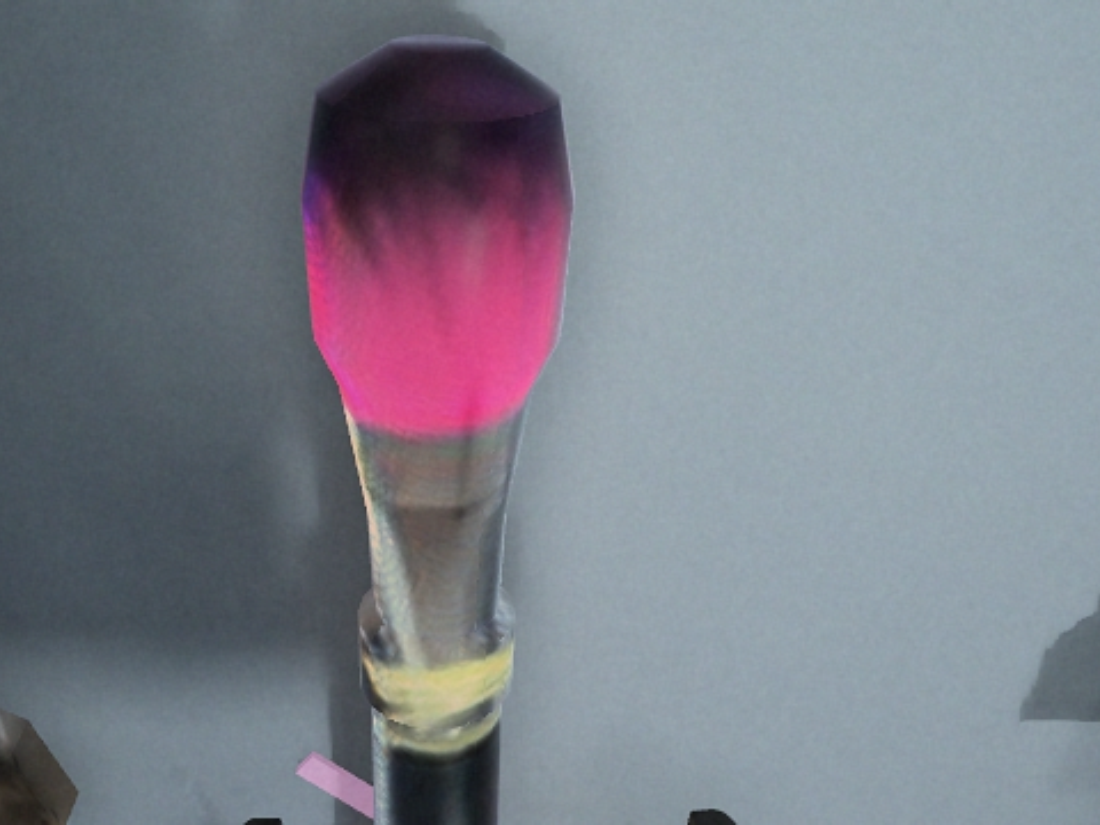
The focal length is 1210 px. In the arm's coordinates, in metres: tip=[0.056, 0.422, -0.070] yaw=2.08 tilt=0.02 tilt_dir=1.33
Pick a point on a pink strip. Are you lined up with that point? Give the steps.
Pink strip: at (349, 782)
Going straight down, the gripper lands at: (484, 724)
Gap right in the image ~ -0.016 m
Gap up in the image ~ -0.019 m
Image right, in the arm's axes = (cos(yaw), sin(yaw)) = (cos(2.08), sin(2.08)) = (-0.487, 0.873)
Image up, in the arm's axes = (-sin(yaw), cos(yaw)) = (-0.873, -0.487)
Move = gap right * image right + gap up * image up = -0.016 * (-0.487, 0.873) + (-0.019) * (-0.873, -0.487) = (0.024, -0.005) m
New position = tip + move = (0.056, 0.422) + (0.024, -0.005) = (0.080, 0.417) m
Distance to move = sqrt(0.024**2 + (-0.005)**2) = 0.025 m
Lined up (within 0.02 m)? 0.025 >= 0.02, so no
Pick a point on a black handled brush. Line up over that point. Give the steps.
Black handled brush: at (480, 202)
Going straight down, the gripper lands at: (484, 724)
Gap right in the image ~ 0.000 m
Gap up in the image ~ 0.057 m
Image right, in the arm's axes = (cos(yaw), sin(yaw)) = (cos(2.08), sin(2.08)) = (-0.487, 0.873)
Image up, in the arm's axes = (-sin(yaw), cos(yaw)) = (-0.873, -0.487)
Move = gap right * image right + gap up * image up = 0.000 * (-0.487, 0.873) + 0.057 * (-0.873, -0.487) = (-0.050, -0.028) m
New position = tip + move = (0.056, 0.422) + (-0.050, -0.028) = (0.006, 0.394) m
Distance to move = sqrt((-0.050)**2 + (-0.028)**2) = 0.057 m
Lined up before moving (within 0.02 m)? 0.057 >= 0.02, so no
